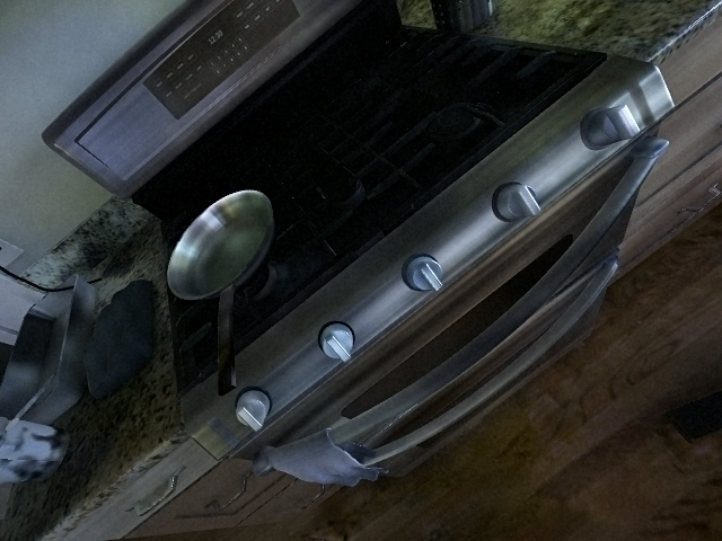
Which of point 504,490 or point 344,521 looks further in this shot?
point 344,521

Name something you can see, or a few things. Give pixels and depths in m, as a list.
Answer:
- drawer [704, 191]: 0.944 m
- baking tray [40, 356]: 0.700 m
- stove knob [424, 276]: 0.387 m
- dish towel [307, 455]: 0.439 m

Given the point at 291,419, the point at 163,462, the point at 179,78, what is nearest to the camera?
the point at 291,419

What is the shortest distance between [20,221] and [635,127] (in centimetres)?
119.3

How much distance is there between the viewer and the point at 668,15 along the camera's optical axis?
1.538 ft

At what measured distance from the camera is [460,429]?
3.373ft

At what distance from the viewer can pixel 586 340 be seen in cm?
111.1

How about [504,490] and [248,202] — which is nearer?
[248,202]

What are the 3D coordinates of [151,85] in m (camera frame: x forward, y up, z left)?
(0.590, 0.354, 0.403)

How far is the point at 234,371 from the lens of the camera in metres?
0.34

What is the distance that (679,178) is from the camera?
0.79 m

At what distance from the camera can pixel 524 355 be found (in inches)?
25.99

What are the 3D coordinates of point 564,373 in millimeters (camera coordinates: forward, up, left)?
(1087, -332, -648)

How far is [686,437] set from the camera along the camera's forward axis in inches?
33.54

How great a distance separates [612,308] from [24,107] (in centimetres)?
167.6

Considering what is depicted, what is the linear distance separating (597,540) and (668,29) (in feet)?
3.65

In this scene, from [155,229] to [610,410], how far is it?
4.546 feet

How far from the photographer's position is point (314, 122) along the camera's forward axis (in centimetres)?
68.7
